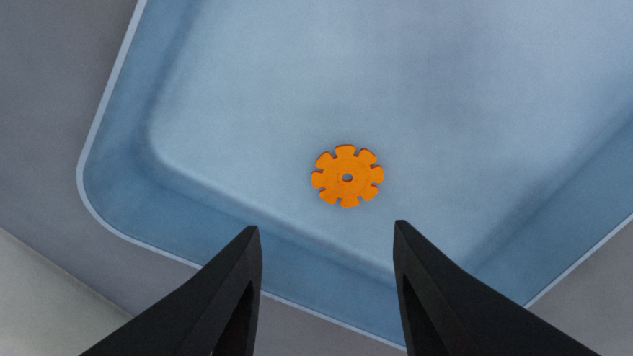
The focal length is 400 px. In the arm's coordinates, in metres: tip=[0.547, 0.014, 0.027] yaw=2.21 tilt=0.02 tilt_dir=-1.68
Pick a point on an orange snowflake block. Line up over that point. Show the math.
Orange snowflake block: at (363, 165)
Spot straight below the gripper: (327, 136)
Gap right in the image ≈ 0.016 m
Gap up in the image ≈ -0.014 m
Image right, in the arm's axes = (cos(yaw), sin(yaw)) = (cos(2.21), sin(2.21)) = (-0.597, 0.803)
Image up, in the arm's axes = (-sin(yaw), cos(yaw)) = (-0.803, -0.597)
Move = gap right · image right + gap up · image up = 0.016 · (-0.597, 0.803) + (-0.014) · (-0.803, -0.597) = (0.002, 0.021) m
New position = tip + move = (0.547, 0.014) + (0.002, 0.021) = (0.549, 0.035) m
Length of the move = √(0.002² + 0.021²) = 0.021 m
Already lined up (within 0.02 m)? 0.021 ≥ 0.02, so no
